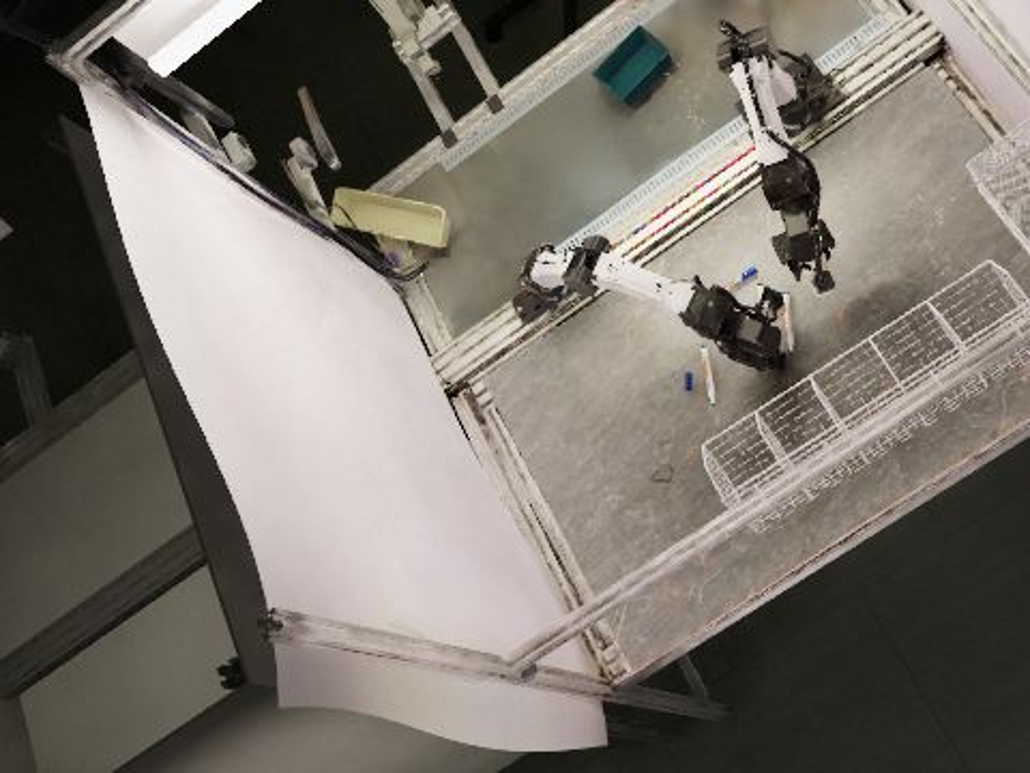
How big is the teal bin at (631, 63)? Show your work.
True size ≈ 15.2 cm
Opposite edges: (609, 92), (658, 40)
Apparent size = √((658 - 609)² + (92 - 40)²) = 71 px
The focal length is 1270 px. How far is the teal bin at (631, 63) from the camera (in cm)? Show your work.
Depth = focal length · true size / apparent size = 1270 · 15.2 / 71 = 271.9 cm
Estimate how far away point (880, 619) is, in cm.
296.4
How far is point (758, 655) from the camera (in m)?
3.054
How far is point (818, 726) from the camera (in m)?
2.949
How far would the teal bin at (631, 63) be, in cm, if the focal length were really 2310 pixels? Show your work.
Depth = focal length · true size / apparent size = 2310 · 15.2 / 71 = 494.5 cm
